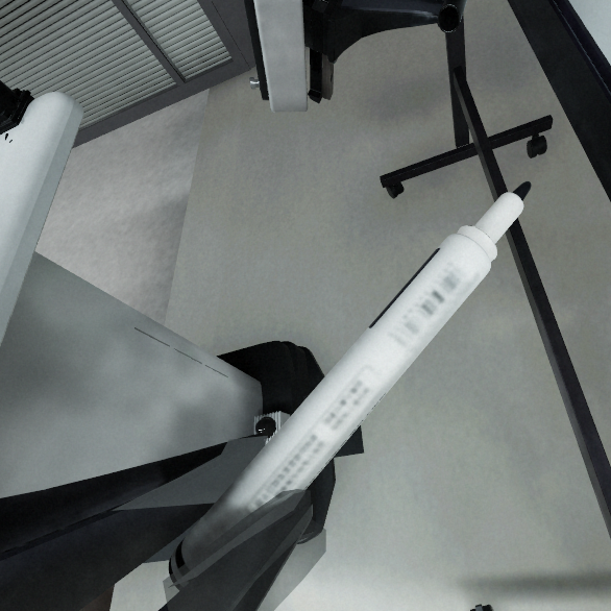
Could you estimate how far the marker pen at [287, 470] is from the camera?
Around 75 millimeters
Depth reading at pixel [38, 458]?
Around 458 millimeters
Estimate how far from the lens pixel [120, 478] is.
Around 76 millimeters
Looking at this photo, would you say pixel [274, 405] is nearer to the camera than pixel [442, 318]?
No
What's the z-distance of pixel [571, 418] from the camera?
Around 380 millimeters
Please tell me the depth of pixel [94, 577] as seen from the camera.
Around 78 millimeters
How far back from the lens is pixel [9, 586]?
Around 67 millimeters
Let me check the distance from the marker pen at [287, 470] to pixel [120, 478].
Around 35 millimeters
